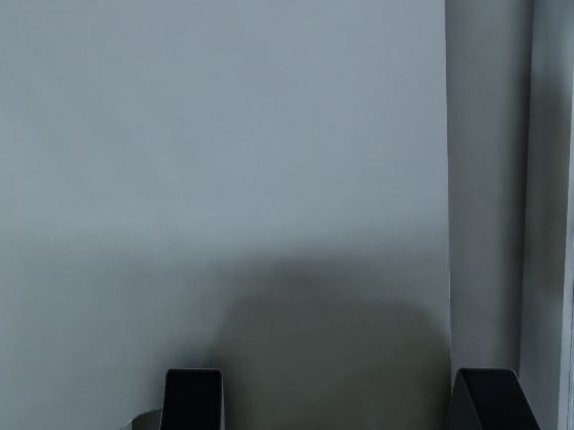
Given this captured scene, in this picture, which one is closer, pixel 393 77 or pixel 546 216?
pixel 393 77

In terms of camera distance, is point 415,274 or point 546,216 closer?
point 415,274

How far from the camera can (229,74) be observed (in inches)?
3.79

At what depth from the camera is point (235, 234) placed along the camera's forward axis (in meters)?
0.095

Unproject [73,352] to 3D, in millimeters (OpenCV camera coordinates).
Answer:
(-31, 20, 93)

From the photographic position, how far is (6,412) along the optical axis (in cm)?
9.2

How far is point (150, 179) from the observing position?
9.5 centimetres

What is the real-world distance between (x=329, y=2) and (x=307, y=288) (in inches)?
1.66

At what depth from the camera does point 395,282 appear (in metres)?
0.096

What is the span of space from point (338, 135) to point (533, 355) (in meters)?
0.075

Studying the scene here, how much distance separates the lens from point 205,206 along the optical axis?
95 mm

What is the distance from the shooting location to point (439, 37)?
98 mm

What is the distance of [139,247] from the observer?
0.094 m

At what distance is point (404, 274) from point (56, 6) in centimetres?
6.4

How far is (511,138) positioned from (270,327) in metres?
0.075

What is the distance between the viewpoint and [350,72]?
0.319ft

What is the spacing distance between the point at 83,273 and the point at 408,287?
47mm

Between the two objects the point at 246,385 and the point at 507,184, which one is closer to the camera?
the point at 246,385

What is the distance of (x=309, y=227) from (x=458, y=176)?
0.183 feet

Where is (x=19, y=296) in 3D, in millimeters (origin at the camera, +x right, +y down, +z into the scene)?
(-39, 12, 93)

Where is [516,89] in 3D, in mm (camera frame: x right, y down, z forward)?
(48, -26, 140)
